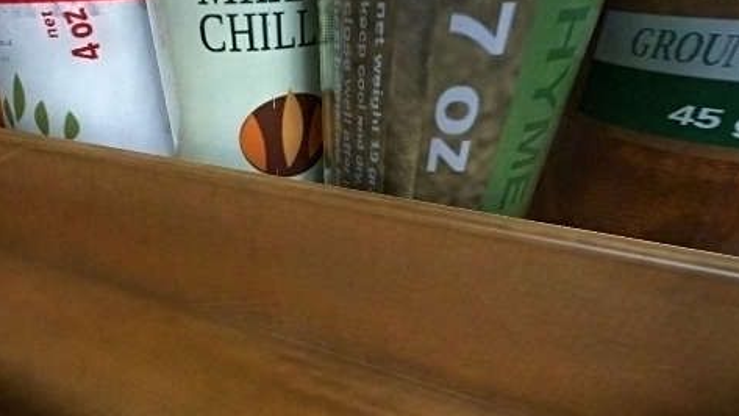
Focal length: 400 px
- pixel (630, 35) camera depth: 7cm
- lens-to-pixel (89, 285) distance: 10cm
- viewer distance to pixel (391, 401): 8cm
